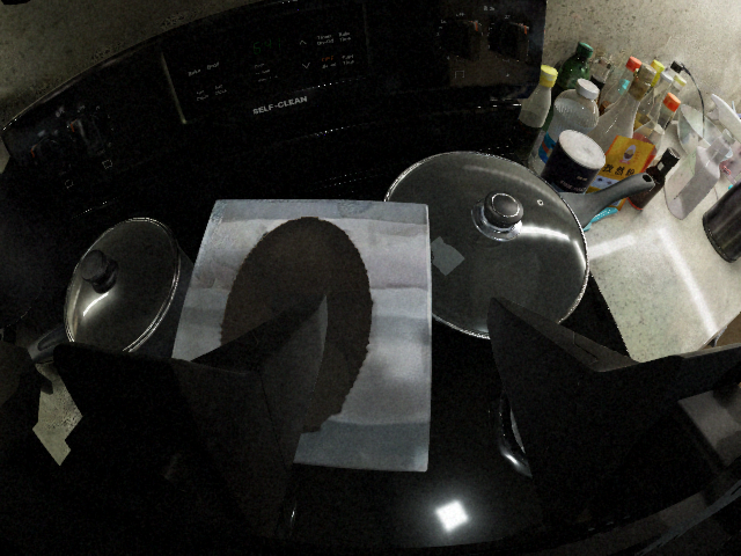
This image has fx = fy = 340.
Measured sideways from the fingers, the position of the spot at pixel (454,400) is 7.8 centimeters to the right.
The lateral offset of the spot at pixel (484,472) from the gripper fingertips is 11.3 centimeters to the right.
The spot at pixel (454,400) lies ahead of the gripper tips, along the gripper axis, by 18.4 centimeters.
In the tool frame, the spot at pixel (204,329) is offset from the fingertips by 8.5 centimeters to the left, 2.0 centimeters down and 1.4 centimeters forward.
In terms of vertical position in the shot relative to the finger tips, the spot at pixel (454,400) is further down.
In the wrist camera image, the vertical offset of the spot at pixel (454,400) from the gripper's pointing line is 22.3 centimeters down.
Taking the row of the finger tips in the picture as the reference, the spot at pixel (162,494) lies below it.
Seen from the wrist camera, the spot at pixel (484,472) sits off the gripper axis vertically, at 27.9 centimeters down.
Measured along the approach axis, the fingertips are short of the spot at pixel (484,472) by 11.6 centimeters.
